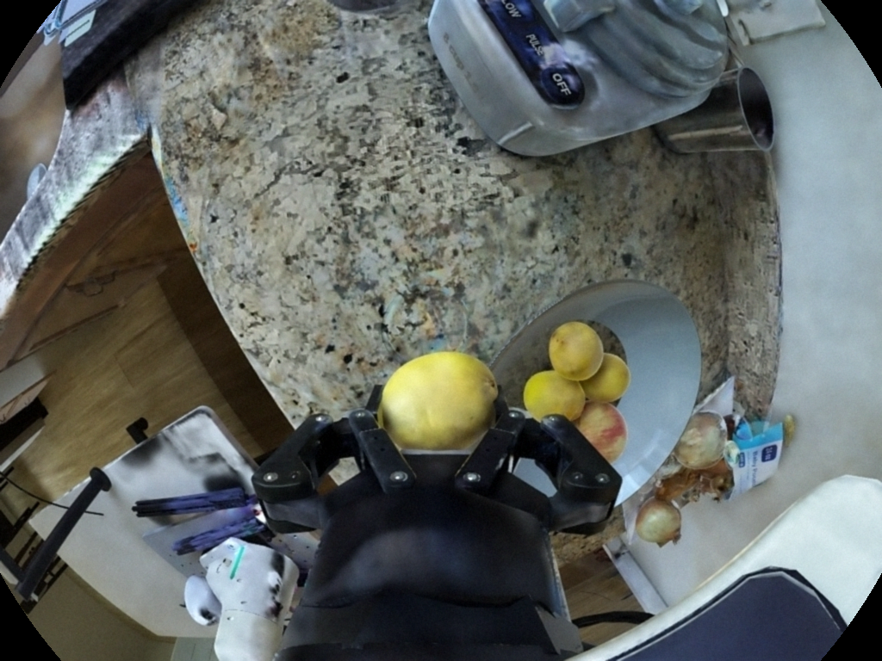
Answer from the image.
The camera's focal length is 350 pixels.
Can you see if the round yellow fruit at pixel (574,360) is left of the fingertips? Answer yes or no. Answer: No.
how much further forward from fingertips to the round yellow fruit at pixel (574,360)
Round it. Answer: 10 cm.
